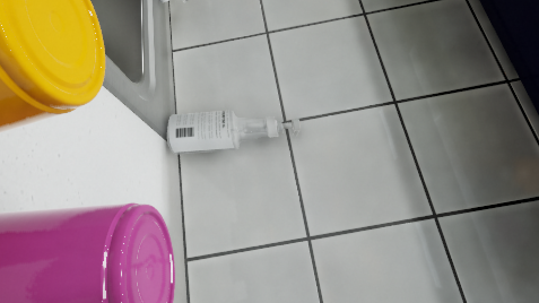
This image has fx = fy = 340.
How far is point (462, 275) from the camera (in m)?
0.498
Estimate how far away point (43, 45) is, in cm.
10.2
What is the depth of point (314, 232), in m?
0.540
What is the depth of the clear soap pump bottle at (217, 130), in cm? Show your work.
Actual size ≈ 21.8 cm
Endpoints: (167, 135), (300, 124)
Size in the image = √((300 − 167)² + (135 − 124)²) = 133 px
Distance = focal length × actual size / size in the image = 340 × 21.8 / 133 = 55.7 cm
